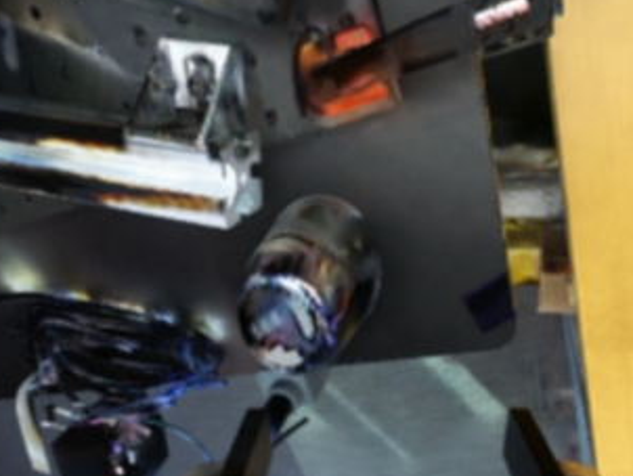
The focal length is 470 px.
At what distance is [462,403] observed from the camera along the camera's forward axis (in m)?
1.230

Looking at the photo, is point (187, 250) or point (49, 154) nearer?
point (49, 154)

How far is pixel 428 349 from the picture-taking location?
0.276 meters

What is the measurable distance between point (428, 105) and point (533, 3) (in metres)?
0.071

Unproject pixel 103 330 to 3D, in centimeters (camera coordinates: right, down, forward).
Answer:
(-15.9, 7.6, 36.8)

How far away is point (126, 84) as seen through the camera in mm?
274

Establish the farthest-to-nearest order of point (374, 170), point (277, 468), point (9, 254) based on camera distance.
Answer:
point (277, 468), point (9, 254), point (374, 170)

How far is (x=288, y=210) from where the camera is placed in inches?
10.75

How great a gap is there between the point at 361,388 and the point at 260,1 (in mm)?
1264

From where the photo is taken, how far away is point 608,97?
28.4cm

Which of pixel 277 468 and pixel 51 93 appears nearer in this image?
pixel 51 93

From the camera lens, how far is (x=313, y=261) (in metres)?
0.226

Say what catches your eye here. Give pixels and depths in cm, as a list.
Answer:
- shiny cup (336, 271): 23.0 cm

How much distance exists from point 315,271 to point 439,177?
80mm

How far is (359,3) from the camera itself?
22.1 centimetres

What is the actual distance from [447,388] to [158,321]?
107.6 cm

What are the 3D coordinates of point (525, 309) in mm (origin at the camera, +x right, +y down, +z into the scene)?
(518, 180, 1082)

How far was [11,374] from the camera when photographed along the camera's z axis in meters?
0.430
